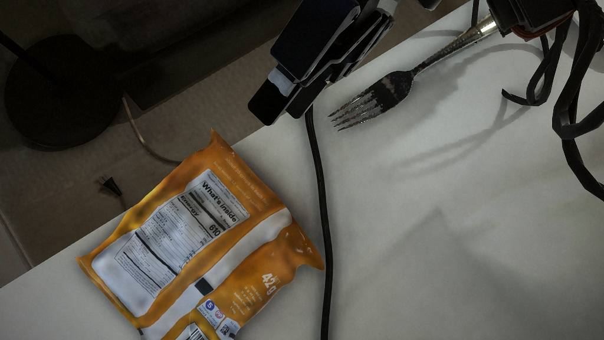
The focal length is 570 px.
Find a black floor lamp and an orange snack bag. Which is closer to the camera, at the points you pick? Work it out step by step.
Black floor lamp: at (84, 101), depth ≈ 121.5 cm
Orange snack bag: at (199, 255), depth ≈ 41.9 cm
Comparison: 41.9 < 121.5
Closer to the camera: orange snack bag
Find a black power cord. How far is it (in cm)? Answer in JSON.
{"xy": [325, 316], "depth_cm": 43.6}
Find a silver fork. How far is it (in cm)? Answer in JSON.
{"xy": [395, 87], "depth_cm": 47.9}
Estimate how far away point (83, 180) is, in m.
1.21
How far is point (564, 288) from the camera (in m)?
0.45
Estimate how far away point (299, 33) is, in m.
0.34
